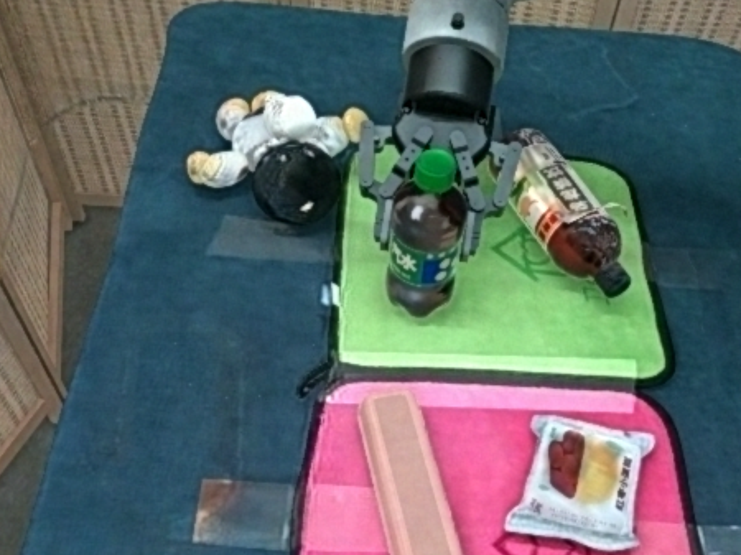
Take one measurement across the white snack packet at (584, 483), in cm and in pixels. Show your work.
True size ≈ 8.0 cm
Edge pixels: (530, 473), (635, 493)
Apparent size = √((635 − 530)² + (493 − 473)²) = 107 px
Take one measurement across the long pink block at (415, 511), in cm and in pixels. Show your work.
True size ≈ 4.5 cm
Edge pixels: (385, 519), (446, 504)
Apparent size = √((446 − 385)² + (519 − 504)²) = 63 px
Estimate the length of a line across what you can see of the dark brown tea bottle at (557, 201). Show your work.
True size ≈ 6.5 cm
Edge pixels: (525, 225), (584, 183)
Apparent size = √((584 − 525)² + (225 − 183)²) = 72 px
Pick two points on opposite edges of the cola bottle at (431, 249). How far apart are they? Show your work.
True size ≈ 5.4 cm
Edge pixels: (392, 245), (457, 253)
Apparent size = √((457 − 392)² + (253 − 245)²) = 65 px
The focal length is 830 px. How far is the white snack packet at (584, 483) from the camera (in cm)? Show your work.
Depth = focal length × true size ÷ apparent size = 830 × 8.0 ÷ 107 = 62.1 cm
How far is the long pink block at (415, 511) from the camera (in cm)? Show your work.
Depth = focal length × true size ÷ apparent size = 830 × 4.5 ÷ 63 = 59.3 cm
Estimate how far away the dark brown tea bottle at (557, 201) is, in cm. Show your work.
Depth = focal length × true size ÷ apparent size = 830 × 6.5 ÷ 72 = 74.9 cm
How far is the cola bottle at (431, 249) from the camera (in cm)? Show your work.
Depth = focal length × true size ÷ apparent size = 830 × 5.4 ÷ 65 = 69.0 cm
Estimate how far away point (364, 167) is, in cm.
68.0
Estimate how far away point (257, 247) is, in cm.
76.5
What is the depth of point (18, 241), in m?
1.387
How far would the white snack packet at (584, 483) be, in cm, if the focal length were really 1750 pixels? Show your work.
Depth = focal length × true size ÷ apparent size = 1750 × 8.0 ÷ 107 = 130.8 cm
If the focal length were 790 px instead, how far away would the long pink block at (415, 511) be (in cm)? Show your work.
Depth = focal length × true size ÷ apparent size = 790 × 4.5 ÷ 63 = 56.4 cm
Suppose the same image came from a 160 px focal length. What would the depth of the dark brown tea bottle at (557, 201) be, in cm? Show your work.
Depth = focal length × true size ÷ apparent size = 160 × 6.5 ÷ 72 = 14.4 cm
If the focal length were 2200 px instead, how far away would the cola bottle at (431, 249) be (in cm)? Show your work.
Depth = focal length × true size ÷ apparent size = 2200 × 5.4 ÷ 65 = 182.8 cm
